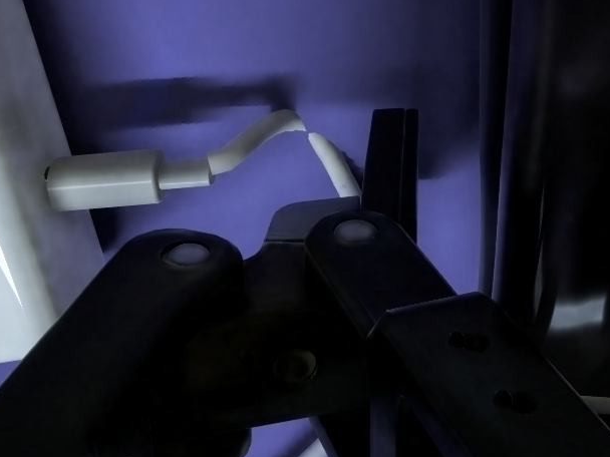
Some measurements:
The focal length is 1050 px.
1. to get to the point at (402,41), which way does the gripper go and how far on each axis
(Unit: mm)
31 left; 19 up; 6 forward
2. Tell me which way, left or right, the TCP should go for the point at (284,98).
left
3. how far forward along the gripper's pointing direction is the point at (284,98) relative to the finger tips
(Unit: mm) Leave out the unit.
6
